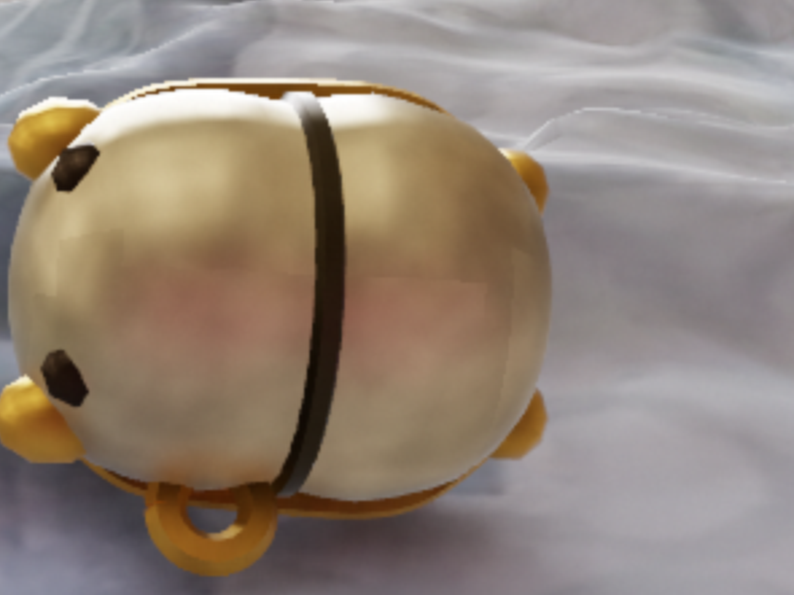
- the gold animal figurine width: 4.2 centimeters
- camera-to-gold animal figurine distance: 11.3 centimeters
